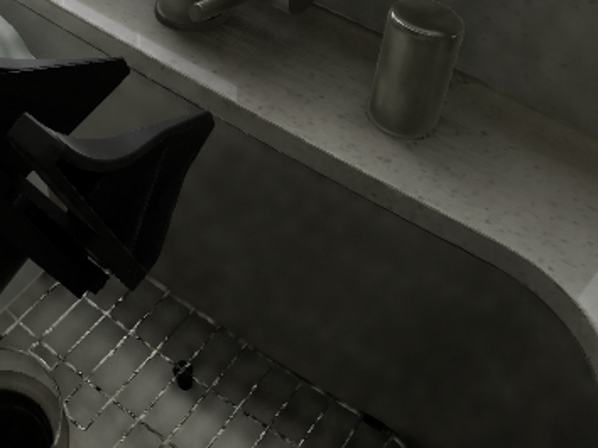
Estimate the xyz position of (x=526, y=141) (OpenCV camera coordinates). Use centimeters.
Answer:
(13.7, -4.9, 37.0)

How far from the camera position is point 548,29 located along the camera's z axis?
355mm

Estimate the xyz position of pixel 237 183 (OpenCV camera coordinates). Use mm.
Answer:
(-39, -25, 409)

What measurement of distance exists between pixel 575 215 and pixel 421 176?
8.9 cm

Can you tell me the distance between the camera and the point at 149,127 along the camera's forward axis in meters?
0.255

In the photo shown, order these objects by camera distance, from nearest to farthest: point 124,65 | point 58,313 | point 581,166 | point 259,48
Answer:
point 124,65 < point 581,166 < point 259,48 < point 58,313

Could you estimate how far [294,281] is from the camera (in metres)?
0.432

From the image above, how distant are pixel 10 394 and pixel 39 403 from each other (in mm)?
30

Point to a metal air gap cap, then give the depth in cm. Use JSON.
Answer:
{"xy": [423, 44], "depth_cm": 31.6}

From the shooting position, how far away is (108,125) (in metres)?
0.458

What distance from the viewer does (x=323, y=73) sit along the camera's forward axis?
1.288 feet

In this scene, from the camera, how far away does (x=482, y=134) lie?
0.370 metres

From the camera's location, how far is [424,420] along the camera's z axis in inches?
17.40

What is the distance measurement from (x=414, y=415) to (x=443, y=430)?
25 mm

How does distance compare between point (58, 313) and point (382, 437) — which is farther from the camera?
point (58, 313)

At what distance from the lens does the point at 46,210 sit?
0.764ft

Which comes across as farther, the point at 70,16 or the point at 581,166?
the point at 70,16

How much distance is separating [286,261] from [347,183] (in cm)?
9.3
